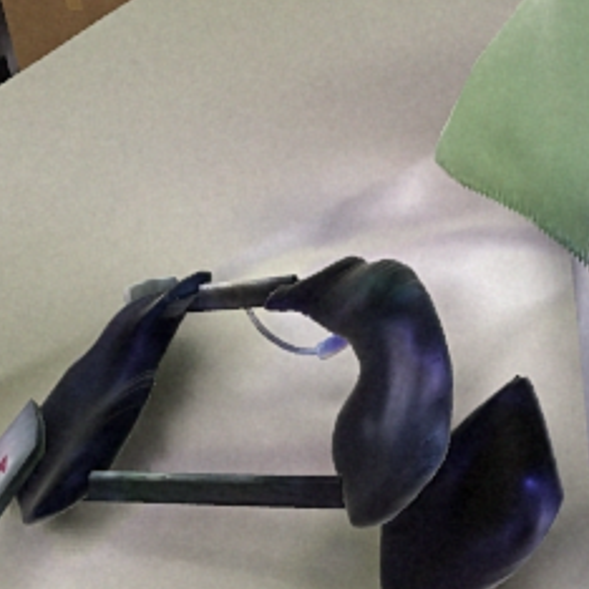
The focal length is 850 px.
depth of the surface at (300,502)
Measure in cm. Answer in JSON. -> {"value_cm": 34.2}
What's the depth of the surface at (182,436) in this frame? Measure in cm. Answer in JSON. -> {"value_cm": 43.5}
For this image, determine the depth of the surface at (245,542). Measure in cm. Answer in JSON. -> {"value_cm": 37.1}
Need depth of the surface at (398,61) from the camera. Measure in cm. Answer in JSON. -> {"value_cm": 94.3}
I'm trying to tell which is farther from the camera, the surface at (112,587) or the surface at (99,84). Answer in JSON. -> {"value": "surface at (99,84)"}
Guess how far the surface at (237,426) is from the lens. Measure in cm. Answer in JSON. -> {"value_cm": 43.8}
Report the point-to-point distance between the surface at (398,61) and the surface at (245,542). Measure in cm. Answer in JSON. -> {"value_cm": 69.1}
